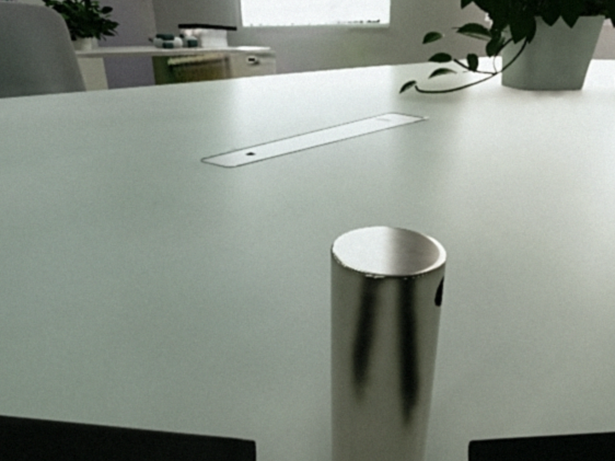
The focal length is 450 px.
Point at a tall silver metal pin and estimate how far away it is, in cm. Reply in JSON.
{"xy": [375, 349], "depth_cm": 7.0}
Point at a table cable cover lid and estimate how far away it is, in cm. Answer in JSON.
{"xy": [371, 128], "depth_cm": 48.9}
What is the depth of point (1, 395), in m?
0.130
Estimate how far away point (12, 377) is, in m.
0.137
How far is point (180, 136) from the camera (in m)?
0.460
